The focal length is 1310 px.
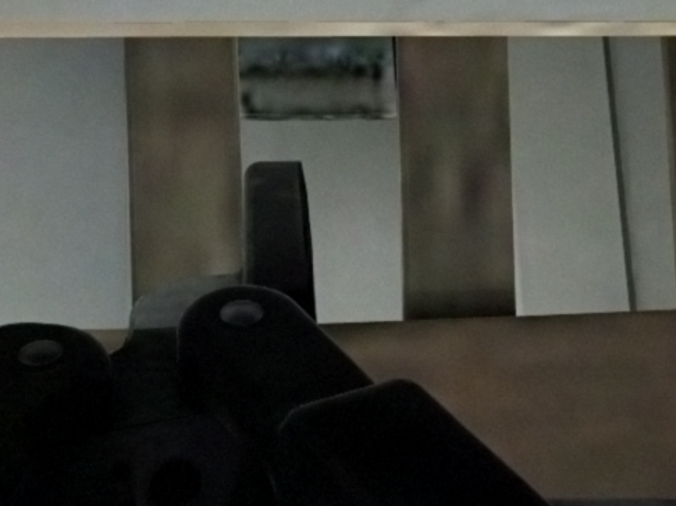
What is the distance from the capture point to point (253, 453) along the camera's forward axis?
0.11 metres

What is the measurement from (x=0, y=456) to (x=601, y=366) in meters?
0.21

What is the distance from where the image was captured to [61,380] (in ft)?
0.37

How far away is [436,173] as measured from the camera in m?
0.30

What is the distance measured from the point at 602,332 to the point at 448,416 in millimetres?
200

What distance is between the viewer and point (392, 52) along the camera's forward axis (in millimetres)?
2083

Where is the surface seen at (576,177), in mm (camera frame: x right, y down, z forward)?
(273, -87, 1524)

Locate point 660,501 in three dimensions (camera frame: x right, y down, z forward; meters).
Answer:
(0.025, 0.019, 0.104)

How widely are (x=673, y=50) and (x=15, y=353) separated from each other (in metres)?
0.22

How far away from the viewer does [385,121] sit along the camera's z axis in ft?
6.85

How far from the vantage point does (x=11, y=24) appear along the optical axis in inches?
8.32

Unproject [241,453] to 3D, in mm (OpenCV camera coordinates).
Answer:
(-9, 19, 124)

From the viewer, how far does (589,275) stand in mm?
1498

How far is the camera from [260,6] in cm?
21.0

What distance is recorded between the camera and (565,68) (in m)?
1.55
